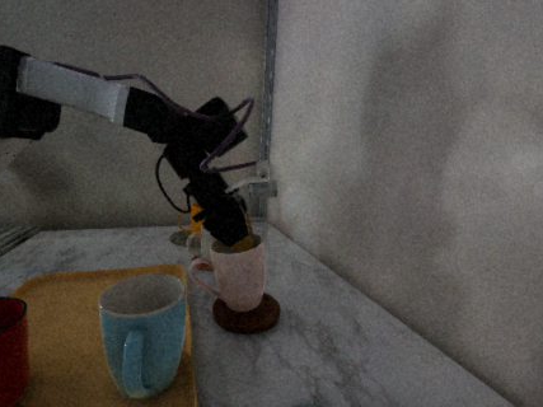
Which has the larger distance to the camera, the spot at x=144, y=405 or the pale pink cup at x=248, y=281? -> The pale pink cup at x=248, y=281 is the more distant one.
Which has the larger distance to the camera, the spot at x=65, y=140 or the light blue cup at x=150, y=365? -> The spot at x=65, y=140 is the more distant one.
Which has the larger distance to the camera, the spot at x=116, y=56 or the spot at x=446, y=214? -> The spot at x=116, y=56 is the more distant one.
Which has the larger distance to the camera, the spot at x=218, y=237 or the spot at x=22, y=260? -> The spot at x=22, y=260 is the more distant one.
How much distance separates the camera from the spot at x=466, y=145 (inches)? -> Looks like 13.9 in.
